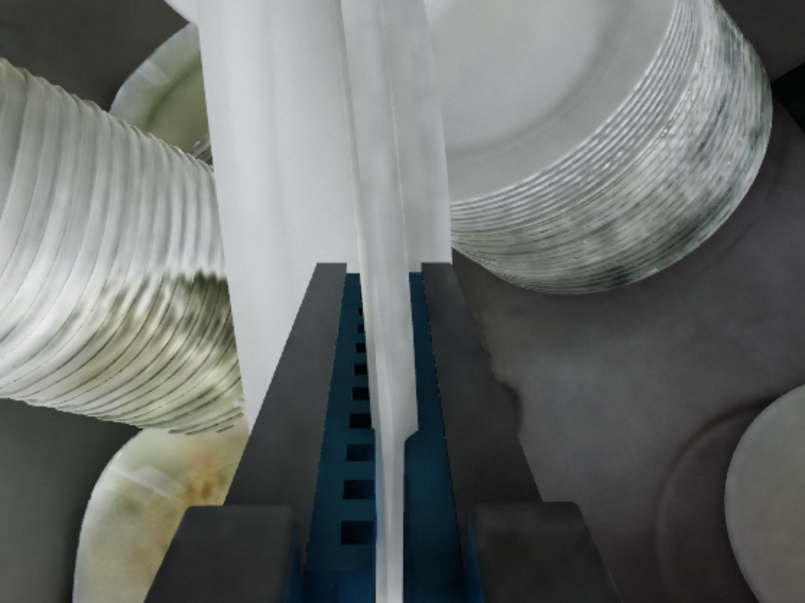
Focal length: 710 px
(1) Moving forward 20cm along where it's aimed, does the hand stay short of the white plate seen at (x=565, y=184)? Yes or no?
Solution: yes
(2) lateral offset of the white plate seen at (x=565, y=184) from the gripper fingers? Tell me briefly.
Solution: Close to 10.2cm to the right.
